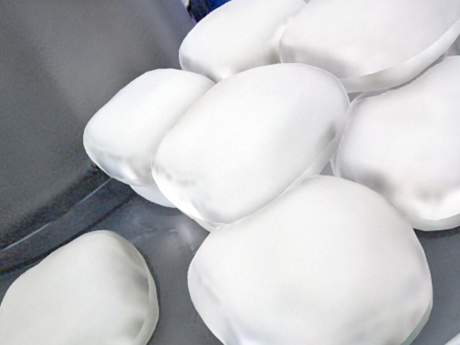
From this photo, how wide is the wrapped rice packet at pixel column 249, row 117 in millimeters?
103mm.
